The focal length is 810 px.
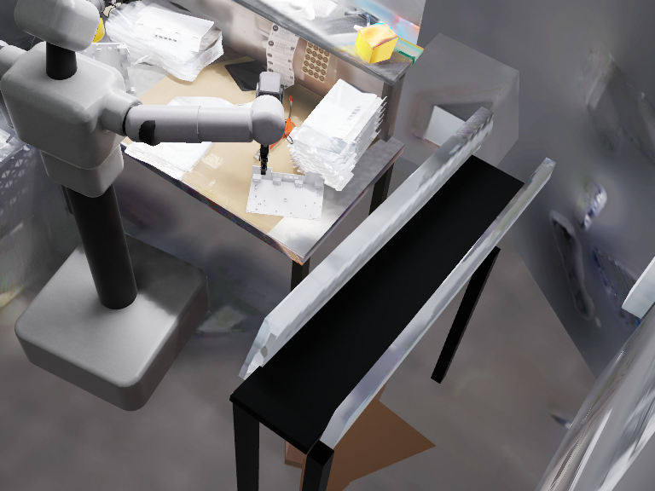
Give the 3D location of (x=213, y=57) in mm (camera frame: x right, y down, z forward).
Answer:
(-378, -625, 2695)

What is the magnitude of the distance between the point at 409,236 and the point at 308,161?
0.506 m

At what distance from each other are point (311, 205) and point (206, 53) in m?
0.667

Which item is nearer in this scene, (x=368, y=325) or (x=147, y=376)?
(x=368, y=325)

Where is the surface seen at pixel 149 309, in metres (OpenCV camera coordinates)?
(-0.601, 0.215, 2.739)

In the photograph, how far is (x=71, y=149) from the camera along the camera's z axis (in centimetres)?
198.2

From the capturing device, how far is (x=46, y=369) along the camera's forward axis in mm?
2776

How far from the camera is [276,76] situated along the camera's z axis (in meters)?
2.200

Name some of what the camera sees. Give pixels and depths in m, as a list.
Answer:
- white housing [287,188]: 2.440 m

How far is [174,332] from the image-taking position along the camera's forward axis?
271.9cm

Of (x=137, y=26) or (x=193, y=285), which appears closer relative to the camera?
(x=137, y=26)

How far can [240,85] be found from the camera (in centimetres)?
267.7

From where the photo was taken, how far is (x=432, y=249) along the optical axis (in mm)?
2030

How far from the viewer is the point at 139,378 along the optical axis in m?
2.601

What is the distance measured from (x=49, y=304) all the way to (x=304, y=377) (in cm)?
137.8

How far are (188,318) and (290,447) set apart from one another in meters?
0.565

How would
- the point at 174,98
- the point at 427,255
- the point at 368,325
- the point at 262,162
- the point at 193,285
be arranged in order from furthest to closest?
the point at 193,285 → the point at 174,98 → the point at 262,162 → the point at 427,255 → the point at 368,325

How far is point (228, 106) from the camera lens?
102.63 inches
